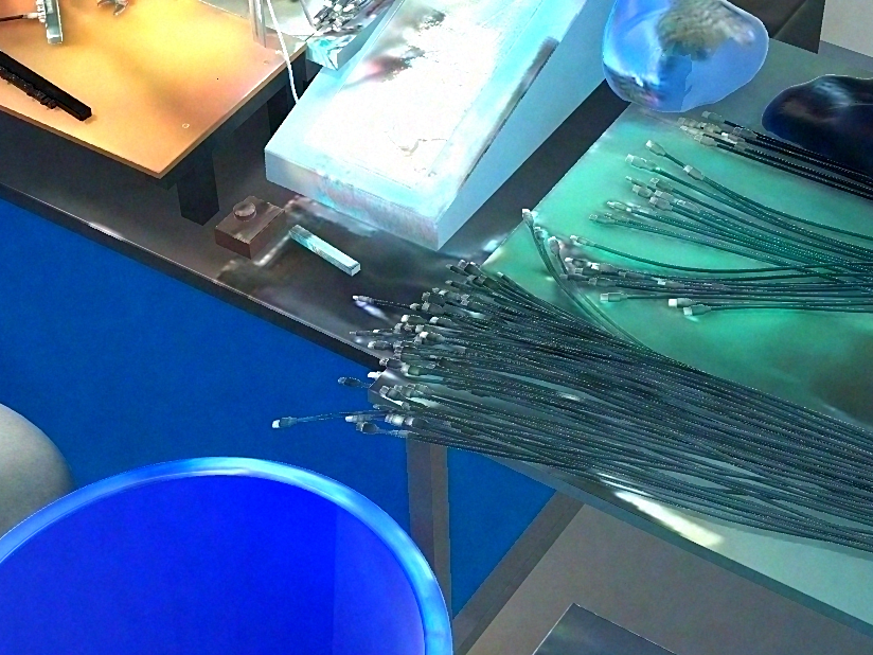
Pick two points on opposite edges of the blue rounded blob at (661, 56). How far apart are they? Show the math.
Actual span ≈ 18.0 cm
Edges: (601, 56), (765, 56)
Span in the image = 765 − 601 = 164 px
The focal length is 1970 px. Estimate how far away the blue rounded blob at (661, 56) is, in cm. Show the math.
Depth = focal length × actual span / span in the image = 1970 × 18.0 / 164 = 216.2 cm
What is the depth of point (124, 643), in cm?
225.7
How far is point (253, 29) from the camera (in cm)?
216.2
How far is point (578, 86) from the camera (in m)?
2.24
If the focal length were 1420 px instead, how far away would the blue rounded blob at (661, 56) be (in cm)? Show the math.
Depth = focal length × actual span / span in the image = 1420 × 18.0 / 164 = 155.9 cm
